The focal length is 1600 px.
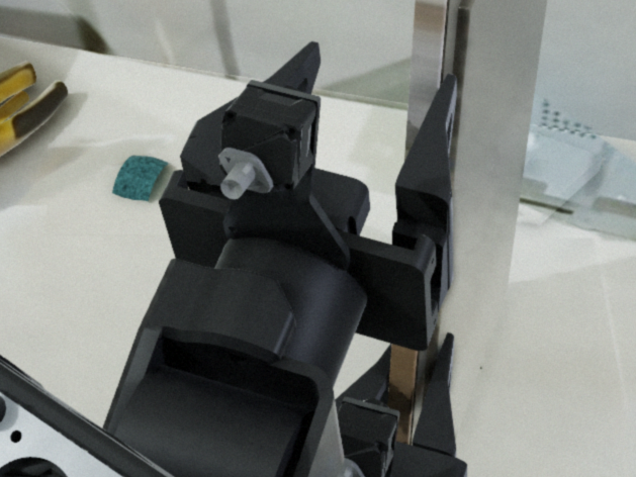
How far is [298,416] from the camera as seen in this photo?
0.541m

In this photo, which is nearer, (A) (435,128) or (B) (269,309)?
(B) (269,309)

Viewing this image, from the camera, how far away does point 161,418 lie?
537 mm

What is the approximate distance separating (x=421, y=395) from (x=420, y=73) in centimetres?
21.8

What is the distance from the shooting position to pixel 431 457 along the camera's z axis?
742mm

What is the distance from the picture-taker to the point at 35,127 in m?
1.180

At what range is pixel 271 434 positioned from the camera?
0.532 meters

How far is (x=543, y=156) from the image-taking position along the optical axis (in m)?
1.156

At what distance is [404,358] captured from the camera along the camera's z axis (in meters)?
0.761

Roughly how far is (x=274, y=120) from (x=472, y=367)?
47.7 centimetres

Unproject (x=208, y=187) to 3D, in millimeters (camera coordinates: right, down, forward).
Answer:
(-42, -19, 609)

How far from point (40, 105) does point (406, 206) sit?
25.60 inches

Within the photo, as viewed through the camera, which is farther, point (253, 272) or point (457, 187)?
point (457, 187)

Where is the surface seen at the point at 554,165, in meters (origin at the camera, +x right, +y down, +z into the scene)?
(0.169, -0.052, 1.149)

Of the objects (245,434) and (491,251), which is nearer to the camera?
(245,434)

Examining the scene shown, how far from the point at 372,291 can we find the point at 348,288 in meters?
0.013

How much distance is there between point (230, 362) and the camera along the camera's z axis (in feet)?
1.822
